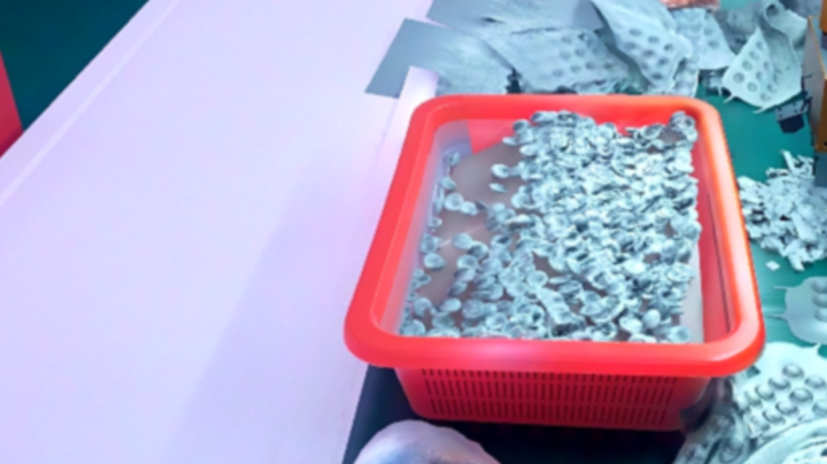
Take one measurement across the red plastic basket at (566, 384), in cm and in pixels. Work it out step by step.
Physical size ~ 33.3 cm
Edge pixels: (366, 260), (752, 263)
Apparent size = sqrt((752 - 366)**2 + (263 - 260)**2) = 386 px
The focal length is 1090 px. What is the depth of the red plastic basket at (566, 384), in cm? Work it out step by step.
Depth = focal length * physical size / apparent size = 1090 * 33.3 / 386 = 94.0 cm
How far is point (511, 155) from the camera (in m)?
1.169
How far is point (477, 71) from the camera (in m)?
1.518
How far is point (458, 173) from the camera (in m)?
1.207
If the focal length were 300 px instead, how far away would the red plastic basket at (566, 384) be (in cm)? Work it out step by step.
Depth = focal length * physical size / apparent size = 300 * 33.3 / 386 = 25.9 cm
